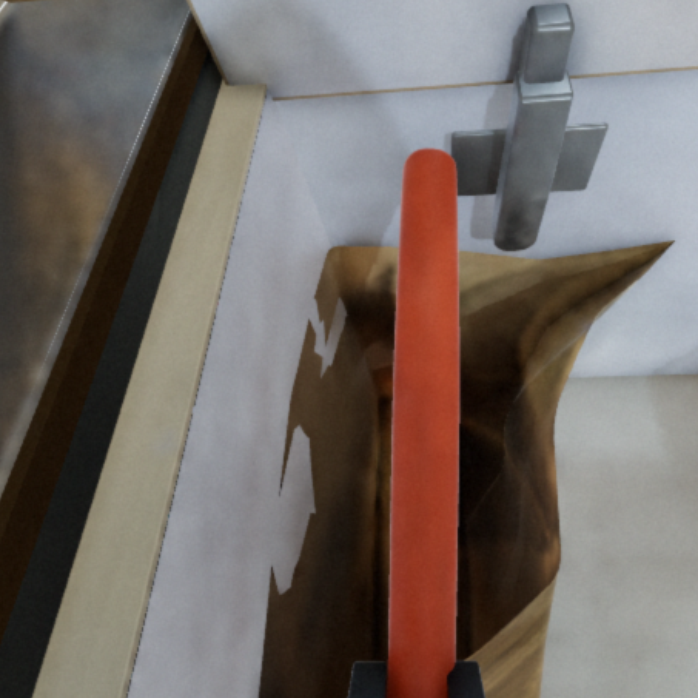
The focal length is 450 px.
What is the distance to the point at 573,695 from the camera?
283 mm

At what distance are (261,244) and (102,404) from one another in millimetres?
65

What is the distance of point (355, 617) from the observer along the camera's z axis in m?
0.254

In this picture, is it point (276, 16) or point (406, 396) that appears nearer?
point (406, 396)

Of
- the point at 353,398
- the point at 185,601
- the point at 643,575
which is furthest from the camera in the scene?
the point at 643,575

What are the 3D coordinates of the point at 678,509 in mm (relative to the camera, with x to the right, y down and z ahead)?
(252, 120, 308)

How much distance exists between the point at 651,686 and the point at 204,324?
0.363 metres

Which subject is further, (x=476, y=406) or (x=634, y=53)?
(x=476, y=406)

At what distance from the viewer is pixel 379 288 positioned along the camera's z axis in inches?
9.83

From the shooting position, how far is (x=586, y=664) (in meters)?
0.288

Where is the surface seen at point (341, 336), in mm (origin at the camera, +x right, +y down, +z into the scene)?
(-1, -8, 246)

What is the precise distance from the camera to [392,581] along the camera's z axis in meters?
0.100

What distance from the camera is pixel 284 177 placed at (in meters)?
0.164

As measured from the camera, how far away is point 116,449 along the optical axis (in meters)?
0.103

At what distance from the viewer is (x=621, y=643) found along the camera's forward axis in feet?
0.942

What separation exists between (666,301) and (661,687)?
0.827ft

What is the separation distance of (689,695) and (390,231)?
0.349 metres
